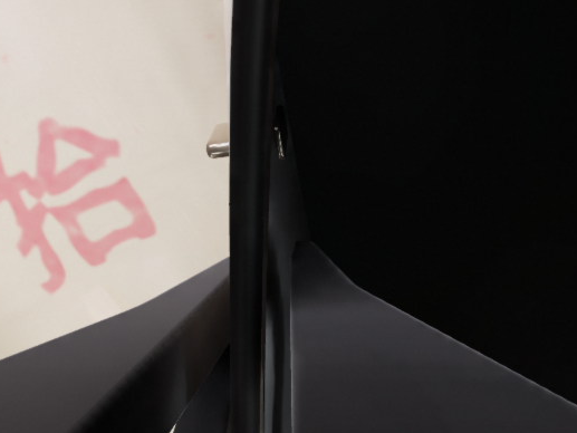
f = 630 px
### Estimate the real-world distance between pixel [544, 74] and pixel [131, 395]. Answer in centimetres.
15.4 cm

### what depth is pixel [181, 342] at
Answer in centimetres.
6.5 cm

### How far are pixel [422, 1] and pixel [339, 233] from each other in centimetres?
7.4 cm

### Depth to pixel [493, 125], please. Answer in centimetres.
17.8 cm

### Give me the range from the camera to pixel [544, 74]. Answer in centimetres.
17.0 cm

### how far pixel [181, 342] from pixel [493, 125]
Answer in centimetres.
13.8 cm

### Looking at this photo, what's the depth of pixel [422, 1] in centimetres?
16.3 cm

